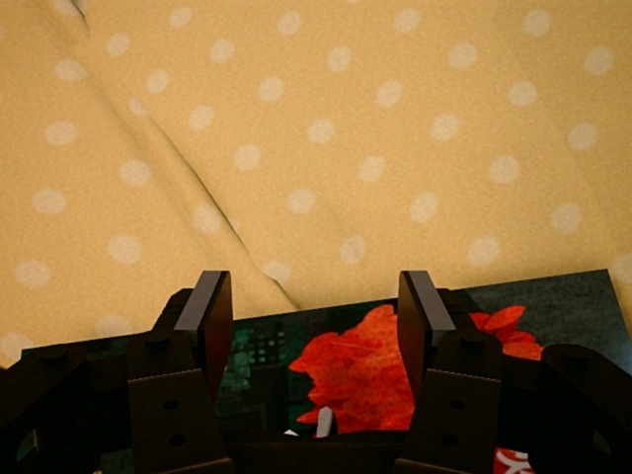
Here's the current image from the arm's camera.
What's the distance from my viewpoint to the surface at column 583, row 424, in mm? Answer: 114mm.
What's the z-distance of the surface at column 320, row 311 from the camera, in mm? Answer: I'd say 216mm.
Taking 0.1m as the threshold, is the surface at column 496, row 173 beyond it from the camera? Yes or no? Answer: yes
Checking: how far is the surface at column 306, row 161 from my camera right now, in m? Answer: It's 0.253m away.
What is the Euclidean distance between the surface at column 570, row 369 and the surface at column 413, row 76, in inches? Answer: I get 6.5in.
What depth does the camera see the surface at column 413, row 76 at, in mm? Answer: Roughly 251mm.
